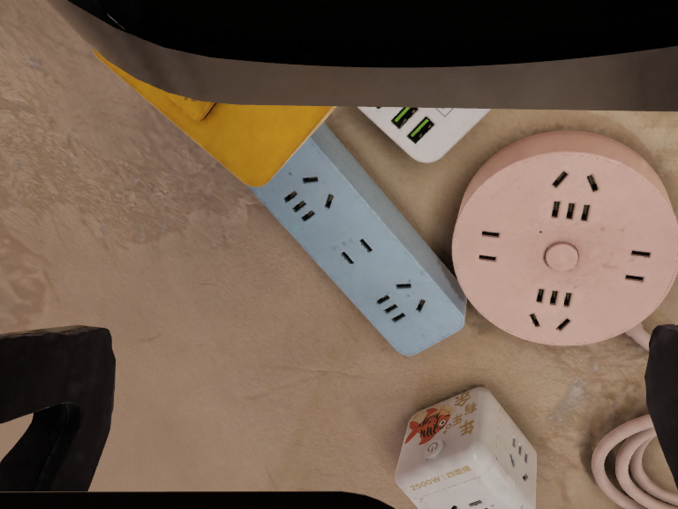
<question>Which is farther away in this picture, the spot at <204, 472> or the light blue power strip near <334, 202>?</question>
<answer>The spot at <204, 472>.</answer>
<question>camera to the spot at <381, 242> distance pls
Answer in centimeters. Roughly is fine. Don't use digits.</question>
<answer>Thirty-three centimetres.</answer>
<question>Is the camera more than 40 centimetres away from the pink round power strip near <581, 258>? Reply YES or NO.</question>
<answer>NO.</answer>
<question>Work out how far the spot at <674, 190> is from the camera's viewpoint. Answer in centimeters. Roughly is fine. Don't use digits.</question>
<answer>Thirty centimetres.</answer>
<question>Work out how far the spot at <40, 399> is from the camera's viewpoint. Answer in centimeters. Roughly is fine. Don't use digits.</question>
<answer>Nine centimetres.</answer>
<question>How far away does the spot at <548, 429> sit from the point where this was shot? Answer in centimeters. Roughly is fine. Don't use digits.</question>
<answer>Thirty-nine centimetres.</answer>
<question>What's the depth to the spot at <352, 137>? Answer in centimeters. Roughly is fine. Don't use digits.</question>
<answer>Thirty-four centimetres.</answer>
